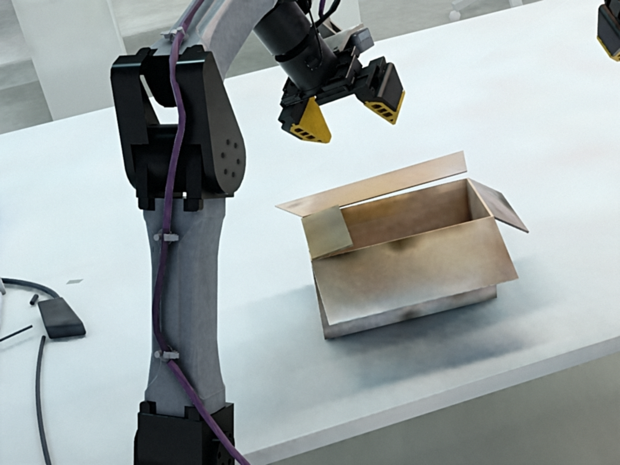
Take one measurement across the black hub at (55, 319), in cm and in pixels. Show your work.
True size: about 4.5 cm
Opposite edges: (43, 323), (75, 313)
Apparent size = sqrt((75 - 43)^2 + (323 - 313)^2) = 34 px
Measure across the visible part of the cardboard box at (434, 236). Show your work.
True size: about 27.5 cm
Opposite edges: (312, 273), (516, 213)
Apparent size = sqrt((516 - 312)^2 + (273 - 213)^2) = 213 px
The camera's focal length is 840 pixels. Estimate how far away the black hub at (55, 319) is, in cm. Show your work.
Depth = focal length * true size / apparent size = 840 * 4.5 / 34 = 111.2 cm
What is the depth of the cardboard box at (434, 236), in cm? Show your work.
Depth = focal length * true size / apparent size = 840 * 27.5 / 213 = 108.5 cm
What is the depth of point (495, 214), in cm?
102.4
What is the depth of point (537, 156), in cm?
138.5
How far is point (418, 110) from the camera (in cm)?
162.6
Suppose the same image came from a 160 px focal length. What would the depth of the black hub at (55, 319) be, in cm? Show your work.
Depth = focal length * true size / apparent size = 160 * 4.5 / 34 = 21.2 cm
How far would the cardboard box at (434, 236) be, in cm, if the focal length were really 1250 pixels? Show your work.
Depth = focal length * true size / apparent size = 1250 * 27.5 / 213 = 161.4 cm
